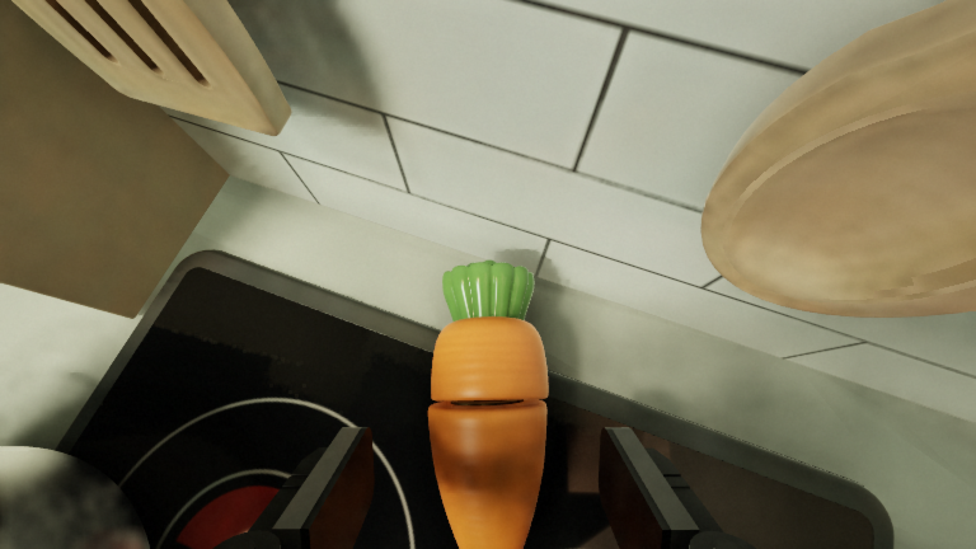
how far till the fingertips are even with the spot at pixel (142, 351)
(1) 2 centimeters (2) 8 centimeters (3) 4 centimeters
3

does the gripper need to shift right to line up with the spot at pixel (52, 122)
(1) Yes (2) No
2

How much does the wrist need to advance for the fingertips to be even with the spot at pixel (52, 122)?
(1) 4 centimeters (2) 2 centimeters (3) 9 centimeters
2

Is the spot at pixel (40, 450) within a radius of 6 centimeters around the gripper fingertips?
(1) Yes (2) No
2

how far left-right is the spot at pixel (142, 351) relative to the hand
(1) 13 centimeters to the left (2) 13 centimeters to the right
1

